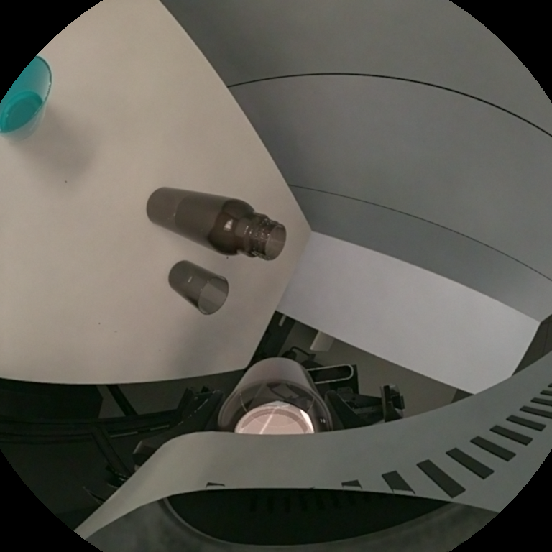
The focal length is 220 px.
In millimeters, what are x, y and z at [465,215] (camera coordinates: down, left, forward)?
(-167, -527, 453)

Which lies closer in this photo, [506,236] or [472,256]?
[506,236]

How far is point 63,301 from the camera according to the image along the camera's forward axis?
0.714 ft

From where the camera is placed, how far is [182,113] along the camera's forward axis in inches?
10.59

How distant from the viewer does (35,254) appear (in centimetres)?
16.5

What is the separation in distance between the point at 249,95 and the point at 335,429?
70.2 cm

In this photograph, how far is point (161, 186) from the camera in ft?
0.993

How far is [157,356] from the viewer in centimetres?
41.7

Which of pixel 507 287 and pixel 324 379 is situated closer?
pixel 324 379

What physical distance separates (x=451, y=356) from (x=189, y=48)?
119.7 cm

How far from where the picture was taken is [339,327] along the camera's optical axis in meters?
0.928

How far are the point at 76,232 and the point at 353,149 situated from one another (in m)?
0.618

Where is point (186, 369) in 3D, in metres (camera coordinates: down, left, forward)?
(0.240, 0.231, 0.515)

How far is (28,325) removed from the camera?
16.8 centimetres

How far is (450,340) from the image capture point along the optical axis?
2.234 feet

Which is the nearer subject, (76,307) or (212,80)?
(76,307)

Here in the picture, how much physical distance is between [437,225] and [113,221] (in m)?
0.790
